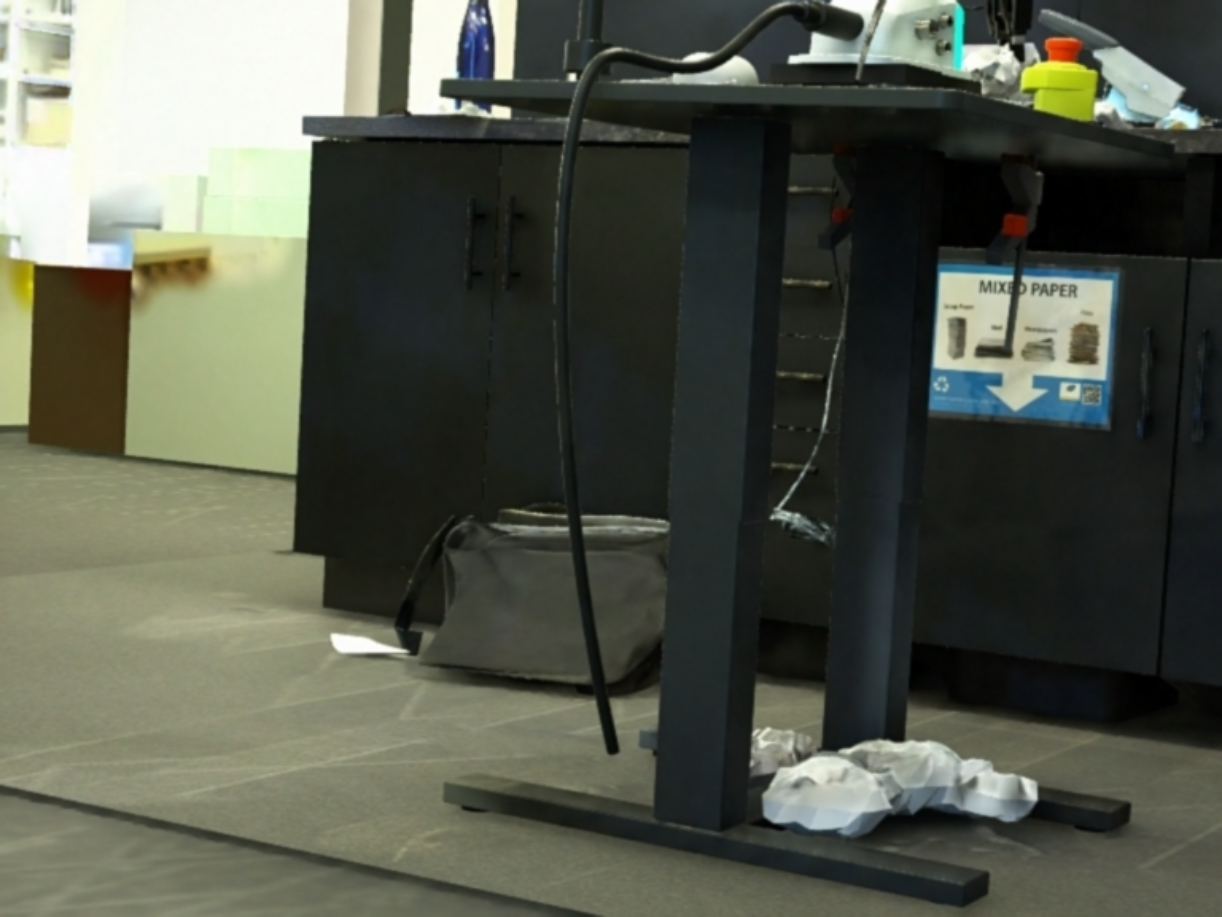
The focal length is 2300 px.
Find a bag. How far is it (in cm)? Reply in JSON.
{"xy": [535, 602], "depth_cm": 350.8}
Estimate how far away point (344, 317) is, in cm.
399.6
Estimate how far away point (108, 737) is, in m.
2.891
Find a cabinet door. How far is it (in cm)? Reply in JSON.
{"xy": [360, 468], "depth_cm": 399.0}
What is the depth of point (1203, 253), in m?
3.230
